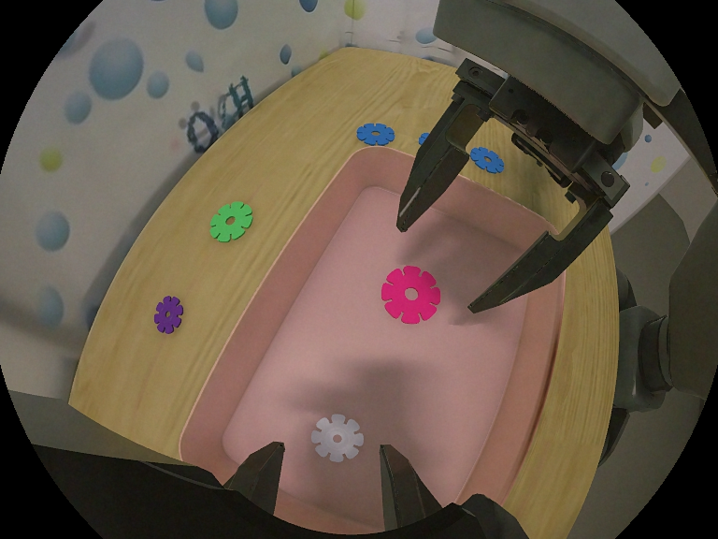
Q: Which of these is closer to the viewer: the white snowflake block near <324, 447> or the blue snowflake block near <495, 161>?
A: white snowflake block
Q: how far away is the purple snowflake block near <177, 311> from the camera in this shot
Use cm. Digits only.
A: 16.4
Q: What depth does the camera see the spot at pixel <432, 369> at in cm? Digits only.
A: 15.3
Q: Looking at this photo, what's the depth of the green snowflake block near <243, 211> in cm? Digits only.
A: 20.3
